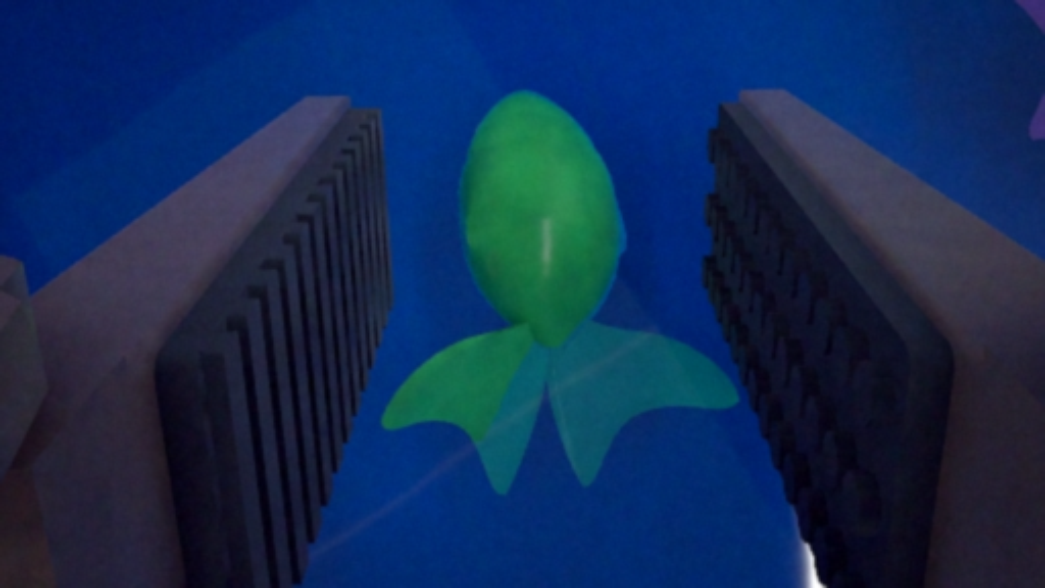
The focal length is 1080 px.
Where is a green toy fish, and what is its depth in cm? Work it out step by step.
Position in the image: (543, 233)
Edge pixels: (469, 434), (571, 116)
Span in the image = sqrt((571 - 469)^2 + (434 - 116)^2) = 334 px
Actual span ≈ 3.2 cm
Distance from the camera = focal length * actual span / span in the image = 1080 * 3.2 / 334 = 10.3 cm
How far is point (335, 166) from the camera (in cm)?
8.0
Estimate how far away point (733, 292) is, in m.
0.09
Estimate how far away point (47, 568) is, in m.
0.04
